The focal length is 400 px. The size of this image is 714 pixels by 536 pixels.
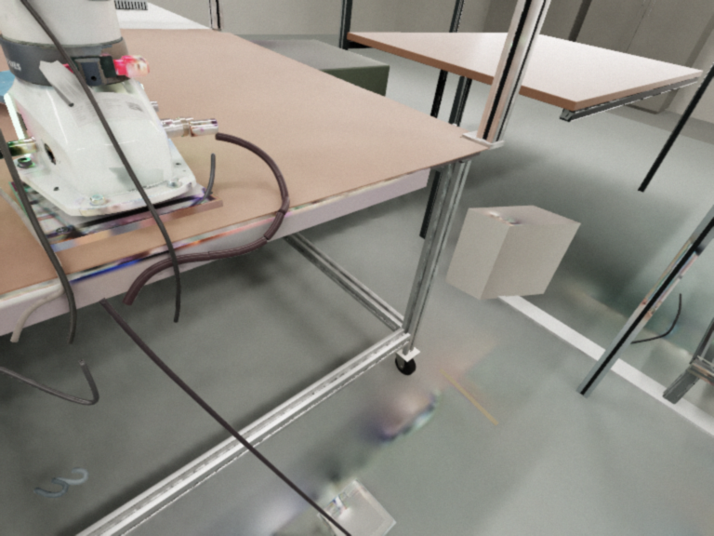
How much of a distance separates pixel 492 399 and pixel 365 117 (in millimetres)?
903

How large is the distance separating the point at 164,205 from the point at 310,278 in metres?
1.11

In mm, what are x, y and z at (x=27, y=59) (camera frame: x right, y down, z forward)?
(-329, -208, 403)

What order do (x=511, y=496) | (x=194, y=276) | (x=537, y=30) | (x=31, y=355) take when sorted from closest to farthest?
(x=537, y=30), (x=511, y=496), (x=31, y=355), (x=194, y=276)

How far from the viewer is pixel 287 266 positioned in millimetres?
1628

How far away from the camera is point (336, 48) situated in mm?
1789

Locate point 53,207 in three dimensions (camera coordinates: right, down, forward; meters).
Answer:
(-0.337, -0.067, 0.449)

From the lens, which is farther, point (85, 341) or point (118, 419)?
point (85, 341)

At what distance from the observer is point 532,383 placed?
1.30 m

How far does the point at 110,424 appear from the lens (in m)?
1.03

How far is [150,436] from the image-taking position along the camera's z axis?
101.8cm

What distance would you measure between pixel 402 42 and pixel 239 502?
1.82 metres

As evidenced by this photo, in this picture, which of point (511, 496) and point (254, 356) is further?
point (254, 356)

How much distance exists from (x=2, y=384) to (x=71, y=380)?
0.16m

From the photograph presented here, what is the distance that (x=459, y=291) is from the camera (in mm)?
1634

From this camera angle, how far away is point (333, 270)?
1352 millimetres

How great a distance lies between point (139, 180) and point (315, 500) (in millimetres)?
825

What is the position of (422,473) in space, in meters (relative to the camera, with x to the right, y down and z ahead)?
(0.167, 0.522, 1.029)

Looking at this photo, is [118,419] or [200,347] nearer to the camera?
[118,419]

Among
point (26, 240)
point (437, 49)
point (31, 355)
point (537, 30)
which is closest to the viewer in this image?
point (26, 240)

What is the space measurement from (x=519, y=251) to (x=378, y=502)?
3.220 feet

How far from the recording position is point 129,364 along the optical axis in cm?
117.8

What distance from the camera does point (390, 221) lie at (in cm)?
200.8
